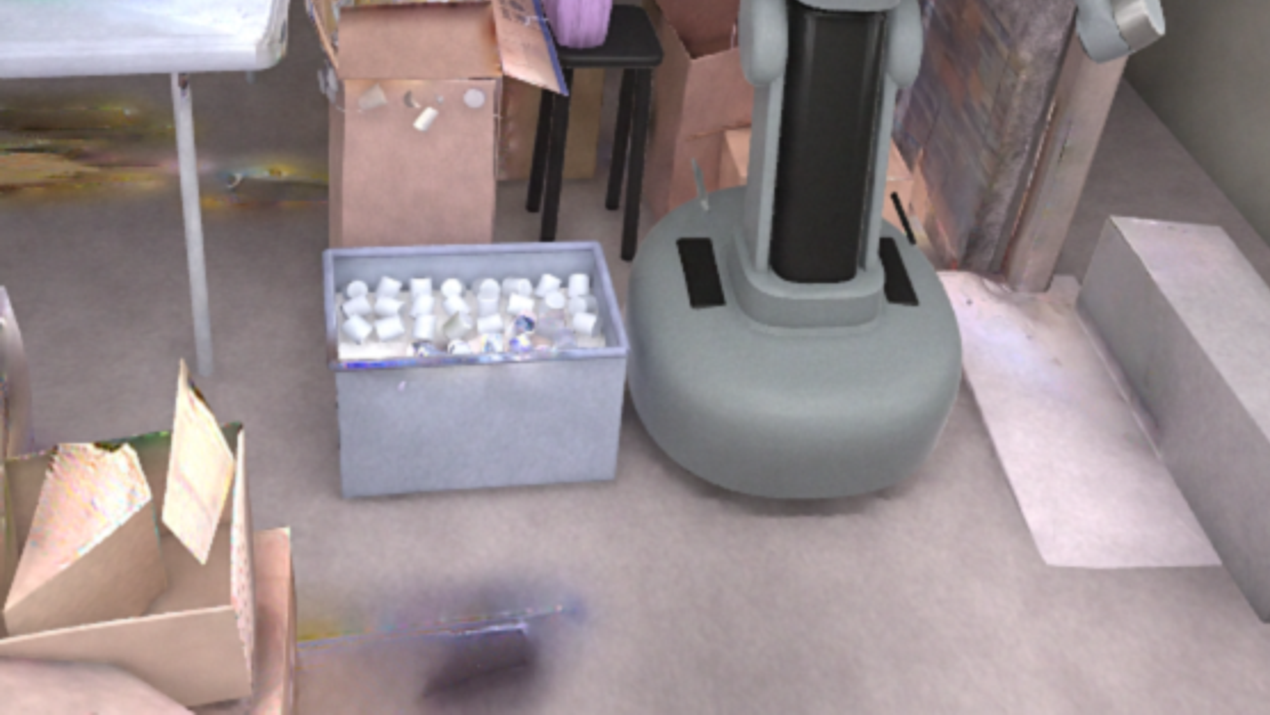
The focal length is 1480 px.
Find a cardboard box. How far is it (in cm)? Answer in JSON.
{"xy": [384, 55], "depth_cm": 224.5}
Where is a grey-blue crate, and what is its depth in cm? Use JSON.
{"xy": [451, 416], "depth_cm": 227.6}
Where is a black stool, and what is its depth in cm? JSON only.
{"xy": [638, 55], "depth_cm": 263.7}
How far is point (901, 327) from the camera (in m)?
2.443
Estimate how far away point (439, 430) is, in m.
2.287
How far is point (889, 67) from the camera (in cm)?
229.6
